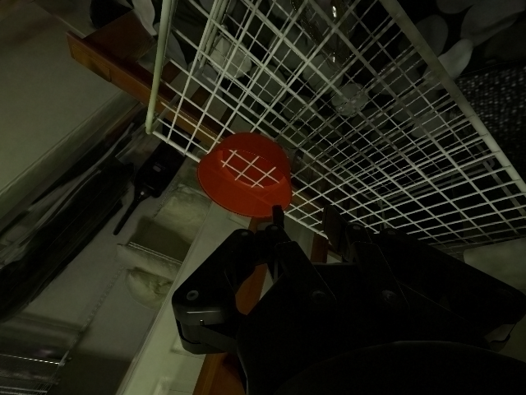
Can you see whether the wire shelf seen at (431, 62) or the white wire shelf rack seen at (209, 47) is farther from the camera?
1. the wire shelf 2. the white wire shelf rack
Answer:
2. the white wire shelf rack
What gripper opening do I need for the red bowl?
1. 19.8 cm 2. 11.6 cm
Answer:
2. 11.6 cm
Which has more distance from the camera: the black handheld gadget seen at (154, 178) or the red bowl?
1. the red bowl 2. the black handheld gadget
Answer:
2. the black handheld gadget
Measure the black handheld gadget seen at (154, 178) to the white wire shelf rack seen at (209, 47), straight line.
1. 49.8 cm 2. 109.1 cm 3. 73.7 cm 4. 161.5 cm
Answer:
4. 161.5 cm
